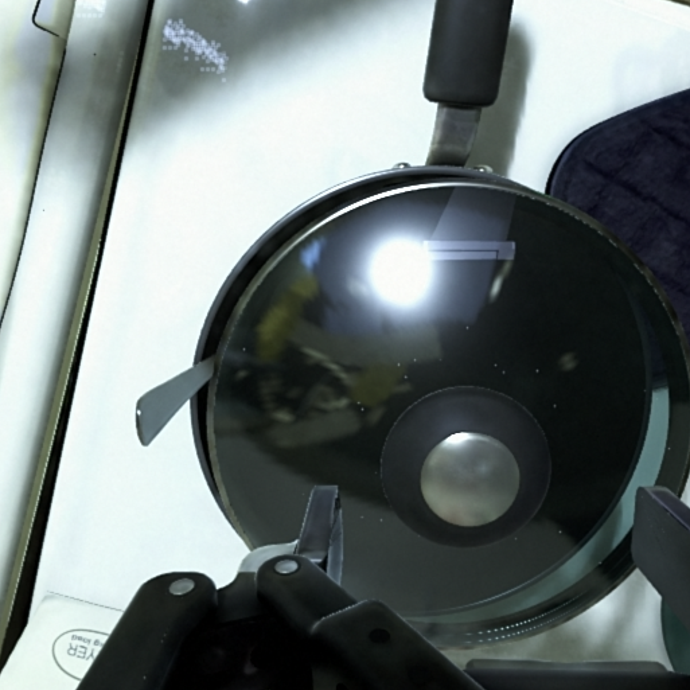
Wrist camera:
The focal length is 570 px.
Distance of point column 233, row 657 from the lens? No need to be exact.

10 centimeters

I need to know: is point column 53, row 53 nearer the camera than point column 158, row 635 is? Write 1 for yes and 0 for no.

0

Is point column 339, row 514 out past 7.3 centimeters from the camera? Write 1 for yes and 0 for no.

1

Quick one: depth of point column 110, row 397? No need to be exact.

34 centimeters

